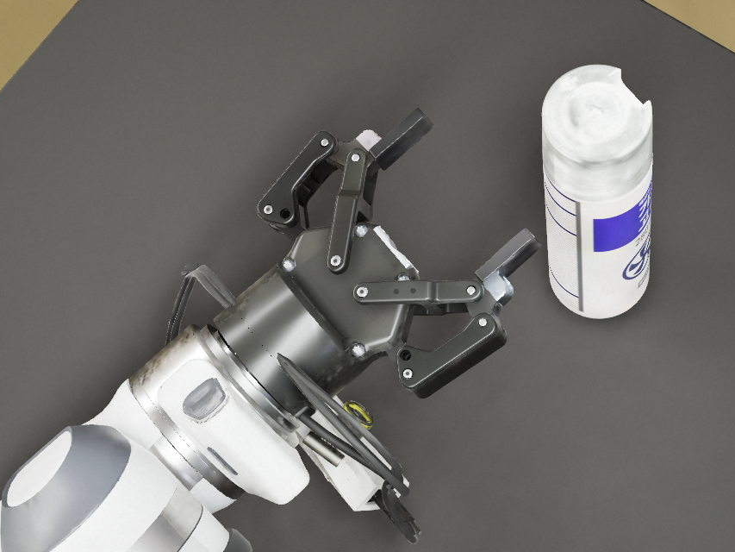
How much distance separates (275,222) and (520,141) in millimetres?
251

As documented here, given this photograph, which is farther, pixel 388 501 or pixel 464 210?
pixel 464 210

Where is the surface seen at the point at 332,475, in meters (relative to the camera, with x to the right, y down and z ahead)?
(-0.020, 0.110, 1.421)

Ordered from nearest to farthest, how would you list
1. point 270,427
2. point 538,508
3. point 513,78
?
point 270,427 < point 538,508 < point 513,78

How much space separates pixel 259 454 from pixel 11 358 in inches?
11.95

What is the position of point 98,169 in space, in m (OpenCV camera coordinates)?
(-0.168, -0.067, 1.609)

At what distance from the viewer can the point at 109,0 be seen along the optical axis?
1.659 meters

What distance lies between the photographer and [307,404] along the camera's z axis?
136.5 cm

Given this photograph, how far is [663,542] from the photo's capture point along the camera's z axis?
147.7 centimetres

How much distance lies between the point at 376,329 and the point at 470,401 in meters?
0.175

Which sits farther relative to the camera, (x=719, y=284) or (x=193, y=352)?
(x=719, y=284)

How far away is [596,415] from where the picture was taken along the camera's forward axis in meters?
1.512

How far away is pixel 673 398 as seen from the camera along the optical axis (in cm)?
151.2

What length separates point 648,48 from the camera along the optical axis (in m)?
1.610

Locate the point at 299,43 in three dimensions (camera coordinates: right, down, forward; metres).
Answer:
(-0.043, -0.147, 1.633)

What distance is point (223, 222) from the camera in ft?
5.202

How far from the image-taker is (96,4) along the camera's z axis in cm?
165.8

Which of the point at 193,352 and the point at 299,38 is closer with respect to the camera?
the point at 193,352

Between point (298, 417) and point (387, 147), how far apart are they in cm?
15.3

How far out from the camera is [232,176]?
159.8 centimetres

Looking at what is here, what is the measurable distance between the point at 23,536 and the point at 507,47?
51.3 cm

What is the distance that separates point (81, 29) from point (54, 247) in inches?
6.07

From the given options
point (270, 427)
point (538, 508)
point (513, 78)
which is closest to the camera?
point (270, 427)
